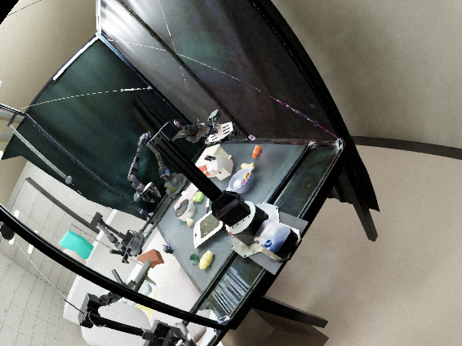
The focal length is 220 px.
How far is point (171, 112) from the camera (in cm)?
142.2
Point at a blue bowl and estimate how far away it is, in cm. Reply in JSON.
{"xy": [250, 179], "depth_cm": 91.6}
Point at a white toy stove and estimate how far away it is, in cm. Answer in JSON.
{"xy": [202, 237], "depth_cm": 90.0}
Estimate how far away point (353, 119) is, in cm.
154.5
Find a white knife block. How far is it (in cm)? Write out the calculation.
Pixel: (221, 163)
Opposite edges: (206, 164), (231, 170)
Apparent span = sqrt((231 - 206)^2 + (170 - 164)^2) = 26 px
Actual span ≈ 13.5 cm
Distance = focal length * actual span / apparent span = 220 * 13.5 / 26 = 114.2 cm
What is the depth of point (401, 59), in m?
0.856
